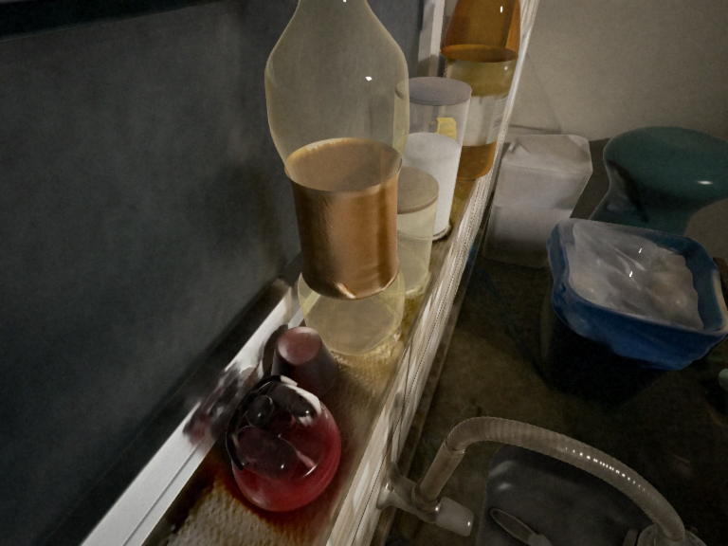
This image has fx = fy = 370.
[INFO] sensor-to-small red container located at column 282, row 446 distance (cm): 16.4
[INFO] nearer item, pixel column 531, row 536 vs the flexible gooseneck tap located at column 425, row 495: flexible gooseneck tap located at column 425, row 495
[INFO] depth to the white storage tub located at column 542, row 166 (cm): 74.3
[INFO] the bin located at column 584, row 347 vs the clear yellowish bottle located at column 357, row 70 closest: clear yellowish bottle
